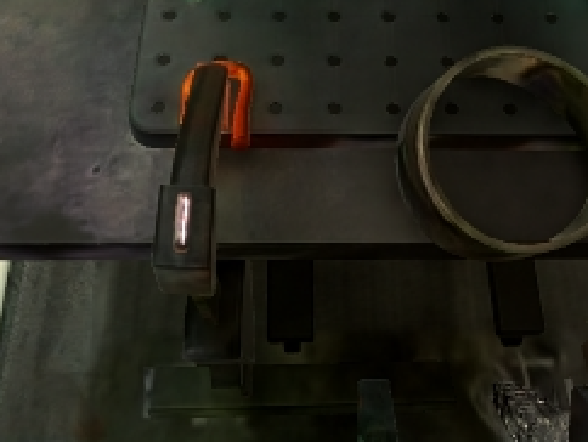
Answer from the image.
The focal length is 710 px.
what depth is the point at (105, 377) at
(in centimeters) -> The depth is 112.9 cm.
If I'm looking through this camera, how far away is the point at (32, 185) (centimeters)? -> 30.9 cm.
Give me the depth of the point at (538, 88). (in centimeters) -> Roughly 29.3 cm.
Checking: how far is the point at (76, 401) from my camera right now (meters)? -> 1.116 m or so.
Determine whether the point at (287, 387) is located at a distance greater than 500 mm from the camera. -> Yep.
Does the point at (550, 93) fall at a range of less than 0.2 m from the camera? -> Nope.
